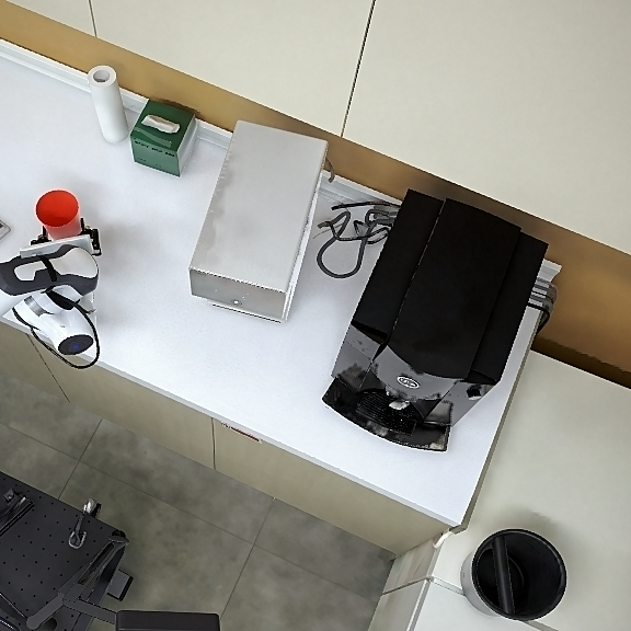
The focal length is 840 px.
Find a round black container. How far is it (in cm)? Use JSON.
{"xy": [530, 576], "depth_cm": 174.1}
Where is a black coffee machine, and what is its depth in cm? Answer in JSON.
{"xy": [415, 325], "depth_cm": 147.9}
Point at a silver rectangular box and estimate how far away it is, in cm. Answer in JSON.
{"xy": [228, 250], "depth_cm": 147.5}
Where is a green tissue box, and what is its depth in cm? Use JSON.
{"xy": [148, 147], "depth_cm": 188.7}
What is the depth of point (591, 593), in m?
1.779
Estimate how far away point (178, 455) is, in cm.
258.7
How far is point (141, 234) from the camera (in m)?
1.909
